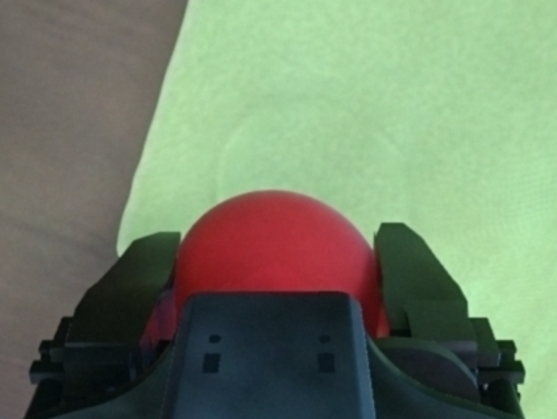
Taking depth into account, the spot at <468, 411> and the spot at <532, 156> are 0.107 metres apart.
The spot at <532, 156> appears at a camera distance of 0.215 metres.
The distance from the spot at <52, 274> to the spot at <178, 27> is 0.092 metres.
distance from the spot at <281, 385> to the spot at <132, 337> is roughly 0.051 metres
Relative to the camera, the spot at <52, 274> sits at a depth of 0.240 metres.
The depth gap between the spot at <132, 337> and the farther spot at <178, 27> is 0.055 metres.
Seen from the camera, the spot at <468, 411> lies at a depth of 0.130 metres.
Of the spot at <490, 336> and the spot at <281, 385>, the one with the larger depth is the spot at <490, 336>.
